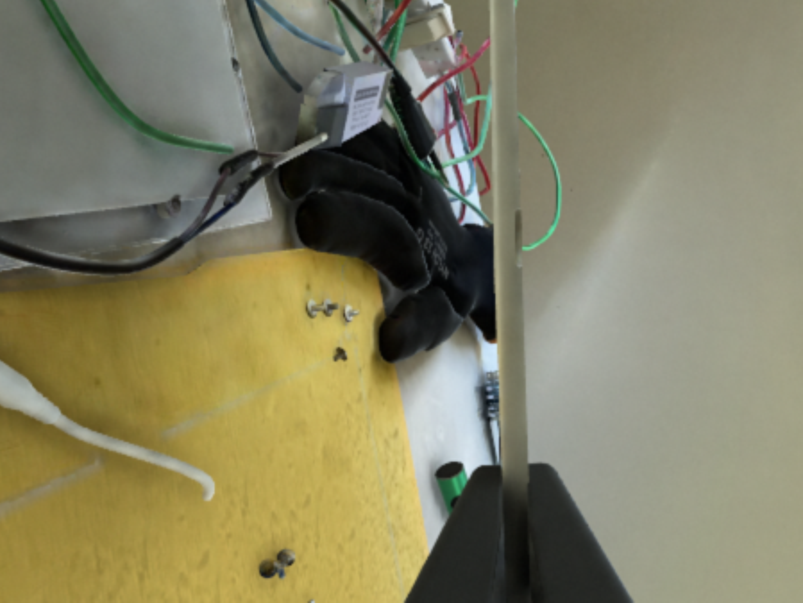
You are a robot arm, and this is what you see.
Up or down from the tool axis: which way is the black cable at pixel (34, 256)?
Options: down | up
down

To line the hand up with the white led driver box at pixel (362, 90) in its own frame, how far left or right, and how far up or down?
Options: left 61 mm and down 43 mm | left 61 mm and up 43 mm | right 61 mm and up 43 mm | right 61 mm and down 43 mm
left 61 mm and down 43 mm

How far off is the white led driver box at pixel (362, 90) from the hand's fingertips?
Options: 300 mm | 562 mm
300 mm

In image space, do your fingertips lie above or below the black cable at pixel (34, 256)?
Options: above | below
below

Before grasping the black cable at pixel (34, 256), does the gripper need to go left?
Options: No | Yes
Yes

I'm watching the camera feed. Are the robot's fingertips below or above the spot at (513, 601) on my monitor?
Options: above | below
above

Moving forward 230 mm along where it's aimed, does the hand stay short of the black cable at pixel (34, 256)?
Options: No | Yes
No

